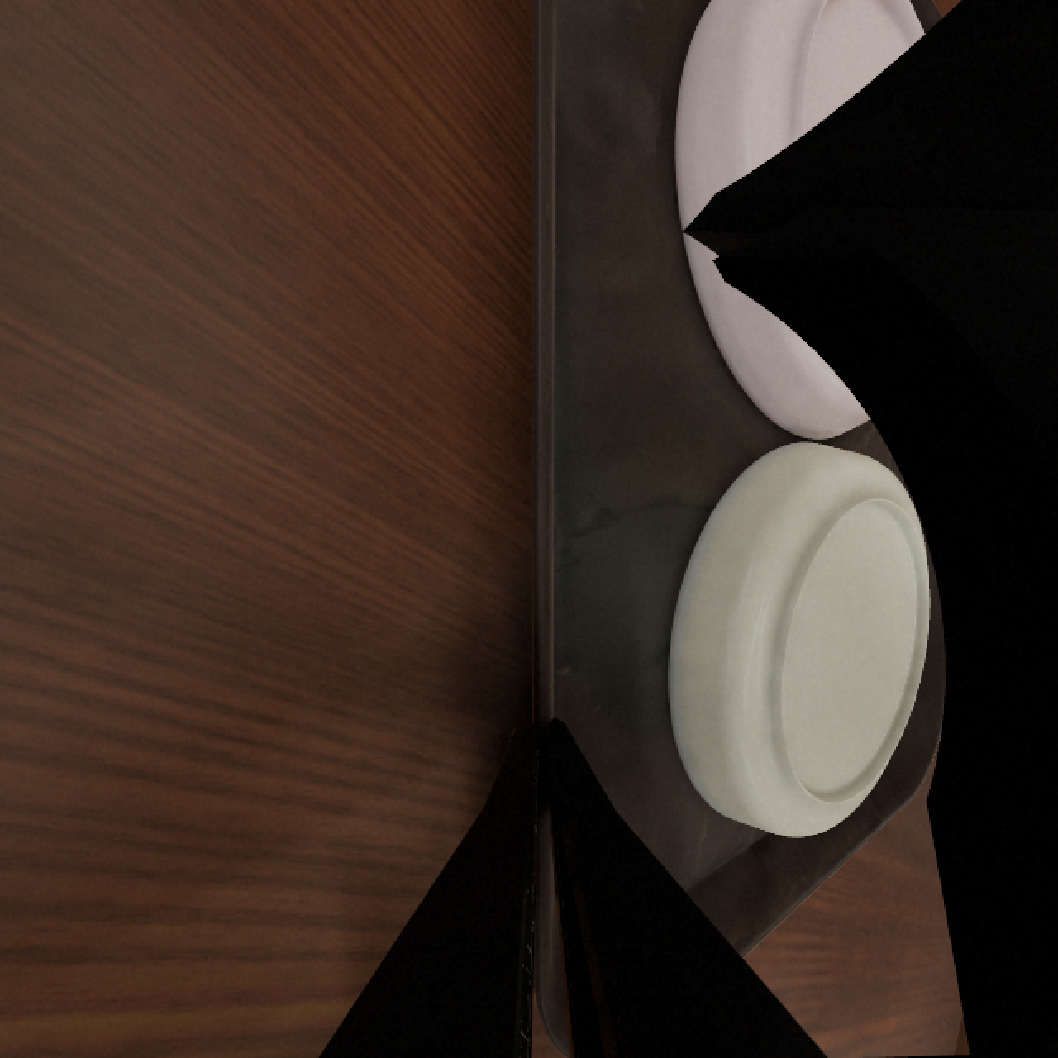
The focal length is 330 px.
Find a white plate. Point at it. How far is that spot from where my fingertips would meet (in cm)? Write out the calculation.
Where the fingertips would meet: pixel (541, 739), depth ≈ 9.3 cm
White plate: pixel (746, 686), depth ≈ 11.3 cm
Forward = object depth - fingertip depth = 11.3 - 9.3 = 2.0 cm
Right of the fingertips ≈ 7.0 cm
Down from the fingertips ≈ -0.5 cm
Distance = √(forward² + right² + down²) = √(2.0² + 7.0² + (-0.5)²) = 7.3 cm
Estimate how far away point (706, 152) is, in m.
0.107
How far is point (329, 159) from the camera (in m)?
0.076
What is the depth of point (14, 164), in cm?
5.7
